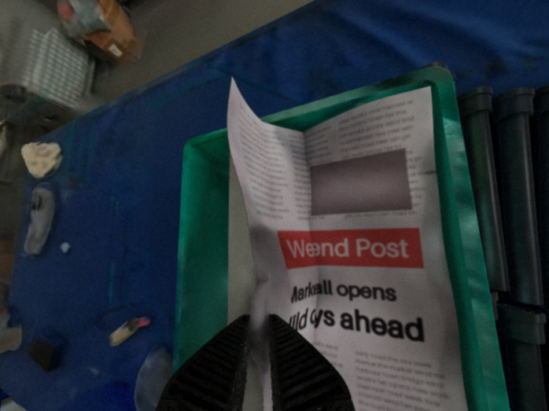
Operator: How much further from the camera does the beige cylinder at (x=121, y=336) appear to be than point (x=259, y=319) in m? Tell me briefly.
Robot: 0.341 m behind.
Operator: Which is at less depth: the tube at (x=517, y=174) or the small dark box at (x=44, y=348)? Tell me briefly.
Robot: The tube.
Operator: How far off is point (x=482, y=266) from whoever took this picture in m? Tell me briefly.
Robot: Approximately 0.150 m.
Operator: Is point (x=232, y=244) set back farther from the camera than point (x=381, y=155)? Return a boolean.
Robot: false
